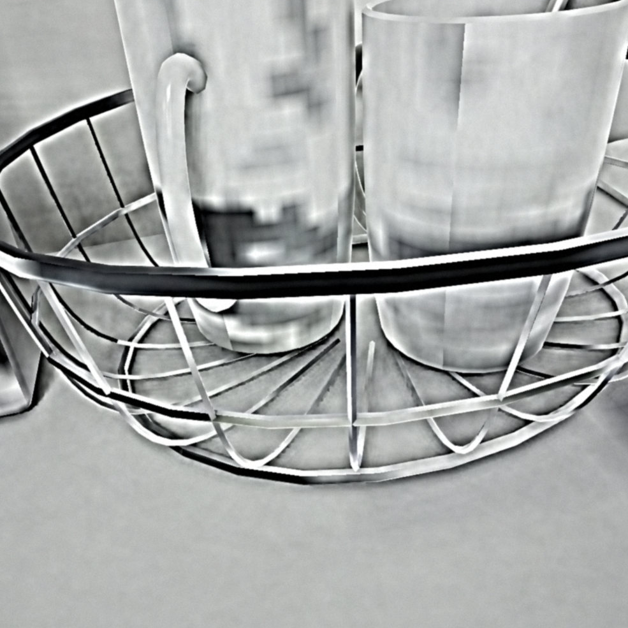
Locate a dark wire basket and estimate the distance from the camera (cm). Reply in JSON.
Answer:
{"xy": [340, 278], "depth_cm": 12.7}

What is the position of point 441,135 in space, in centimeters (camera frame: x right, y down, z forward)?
(4.0, -5.7, 18.8)

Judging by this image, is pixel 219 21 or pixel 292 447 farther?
pixel 292 447

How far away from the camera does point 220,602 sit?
18.2 cm

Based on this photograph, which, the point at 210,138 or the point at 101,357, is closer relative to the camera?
the point at 210,138

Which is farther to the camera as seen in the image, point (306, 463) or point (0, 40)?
point (0, 40)

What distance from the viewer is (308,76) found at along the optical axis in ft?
0.647

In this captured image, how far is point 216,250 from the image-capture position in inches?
9.04

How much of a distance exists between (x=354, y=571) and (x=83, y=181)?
0.919 ft

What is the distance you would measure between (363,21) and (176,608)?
19.8cm

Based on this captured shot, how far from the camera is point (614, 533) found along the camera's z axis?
19.6cm

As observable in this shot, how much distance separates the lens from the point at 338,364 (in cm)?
25.9

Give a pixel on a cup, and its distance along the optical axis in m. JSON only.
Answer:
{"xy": [220, 149], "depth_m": 0.204}

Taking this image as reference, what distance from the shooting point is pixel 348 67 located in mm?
211

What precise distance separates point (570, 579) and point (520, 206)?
0.377 feet

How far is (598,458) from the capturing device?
0.221m

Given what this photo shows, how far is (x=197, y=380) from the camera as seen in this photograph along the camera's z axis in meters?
0.158

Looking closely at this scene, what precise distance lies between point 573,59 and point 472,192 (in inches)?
1.86

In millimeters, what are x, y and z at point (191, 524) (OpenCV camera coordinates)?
(-42, 72, 205)
